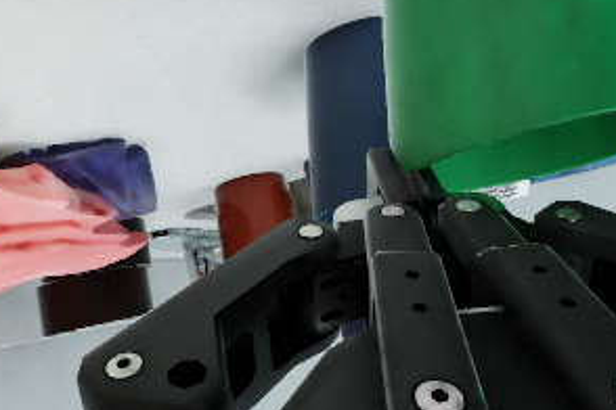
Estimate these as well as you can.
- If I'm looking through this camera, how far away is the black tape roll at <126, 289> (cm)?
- approx. 57.9 cm
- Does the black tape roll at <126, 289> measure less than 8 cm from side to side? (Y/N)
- Y
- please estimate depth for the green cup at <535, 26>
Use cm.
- approx. 12.9 cm
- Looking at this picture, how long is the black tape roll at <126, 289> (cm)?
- approx. 10.9 cm
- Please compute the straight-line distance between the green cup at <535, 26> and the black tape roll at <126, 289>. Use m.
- approx. 0.506 m
